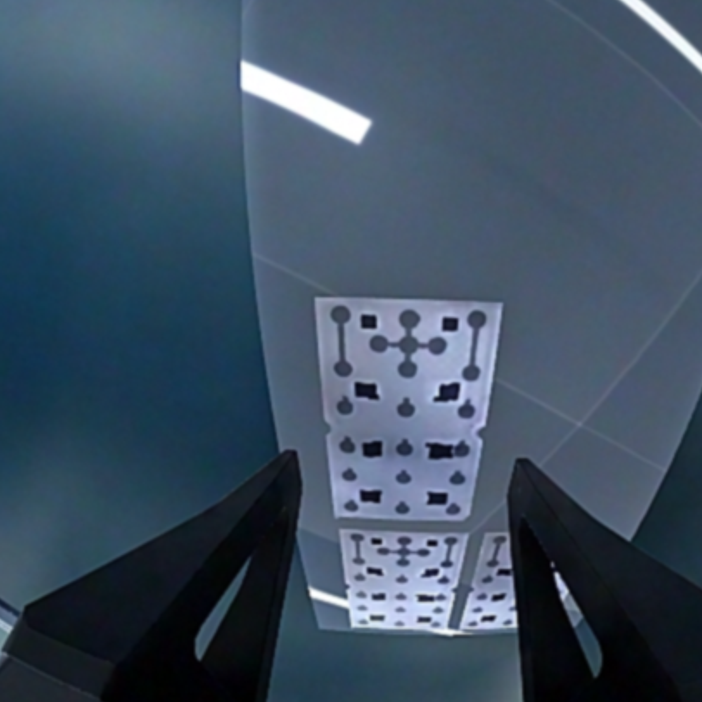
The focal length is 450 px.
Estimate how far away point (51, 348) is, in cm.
11.9
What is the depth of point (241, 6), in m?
0.07
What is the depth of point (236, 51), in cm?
8.0
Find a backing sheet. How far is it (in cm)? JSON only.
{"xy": [652, 139], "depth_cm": 8.2}
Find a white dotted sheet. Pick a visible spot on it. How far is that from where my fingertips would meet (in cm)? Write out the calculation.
Where the fingertips would meet: pixel (405, 474), depth ≈ 11.0 cm
White dotted sheet: pixel (402, 459), depth ≈ 12.7 cm
Ahead = object depth − fingertip depth = 12.7 − 11.0 = 1.7 cm
Right of the fingertips ≈ -0.1 cm
Down from the fingertips ≈ 0.0 cm
Total distance = √(ahead² + right² + down²) = √(1.7² + (-0.1)² + 0.0²) = 1.7 cm
